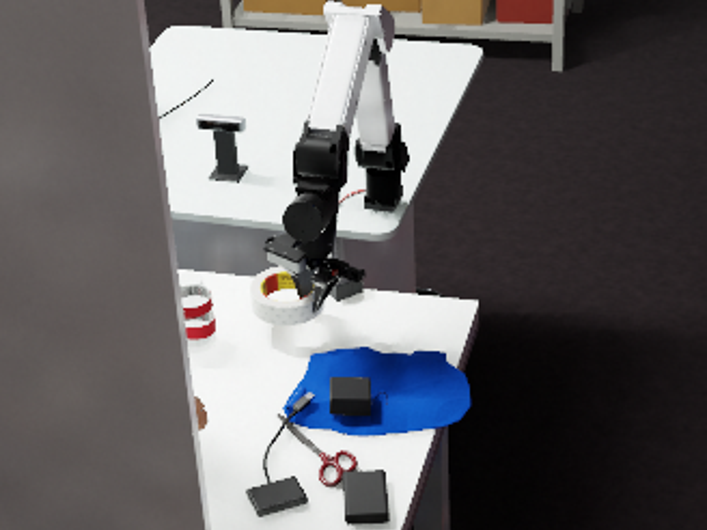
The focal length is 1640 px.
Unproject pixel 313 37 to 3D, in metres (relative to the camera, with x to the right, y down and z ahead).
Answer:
(-0.083, -0.470, 3.408)

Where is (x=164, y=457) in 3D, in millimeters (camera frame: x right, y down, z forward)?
(-241, 247, 2085)

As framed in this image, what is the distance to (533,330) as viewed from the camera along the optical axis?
3.799 meters

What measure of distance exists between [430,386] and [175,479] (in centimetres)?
46.1

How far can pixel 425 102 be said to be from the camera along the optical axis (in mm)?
3144

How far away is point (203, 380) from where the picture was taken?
2.454 metres

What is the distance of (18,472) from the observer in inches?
85.54

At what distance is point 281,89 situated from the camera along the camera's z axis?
3222 mm

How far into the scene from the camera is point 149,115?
1801mm

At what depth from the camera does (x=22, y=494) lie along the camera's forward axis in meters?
2.194

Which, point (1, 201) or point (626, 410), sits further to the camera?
point (626, 410)

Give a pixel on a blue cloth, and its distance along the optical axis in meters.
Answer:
[419, 399], 2.375 meters

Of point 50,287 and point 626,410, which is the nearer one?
point 50,287

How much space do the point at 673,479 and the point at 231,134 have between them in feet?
3.839

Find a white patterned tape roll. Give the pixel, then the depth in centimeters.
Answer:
(274,274), 254.8 centimeters

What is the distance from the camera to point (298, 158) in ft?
7.807

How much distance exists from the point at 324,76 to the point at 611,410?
139.4 cm

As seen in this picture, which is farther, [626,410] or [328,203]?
[626,410]

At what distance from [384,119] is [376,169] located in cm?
14.2
